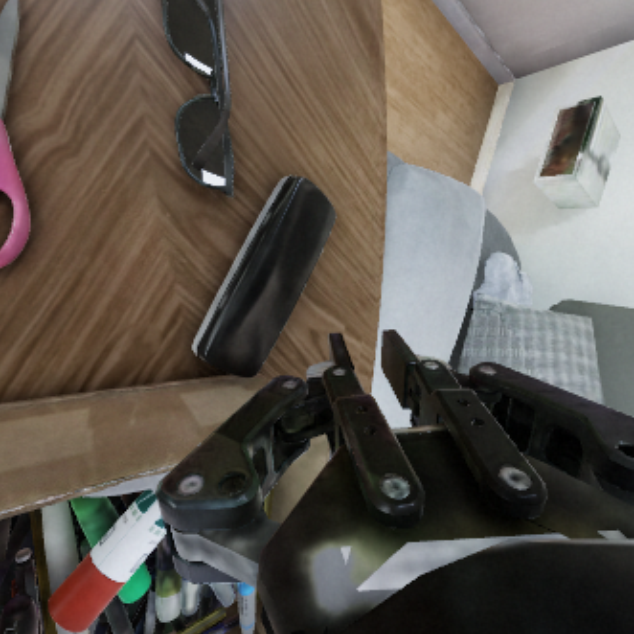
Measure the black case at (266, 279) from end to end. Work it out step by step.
Real size ≈ 15.6 cm
Edges: (221, 369), (314, 184)
Size in pixels = sqrt((314 - 221)^2 + (369 - 184)^2) = 207 px
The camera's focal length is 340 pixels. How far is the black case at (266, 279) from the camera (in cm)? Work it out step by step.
Distance from the camera = focal length * real size / size in pixels = 340 * 15.6 / 207 = 25.6 cm
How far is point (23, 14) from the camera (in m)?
0.177
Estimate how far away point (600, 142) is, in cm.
136.8
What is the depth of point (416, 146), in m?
1.675
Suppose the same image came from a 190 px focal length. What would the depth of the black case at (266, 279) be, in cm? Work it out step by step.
Distance from the camera = focal length * real size / size in pixels = 190 * 15.6 / 207 = 14.3 cm
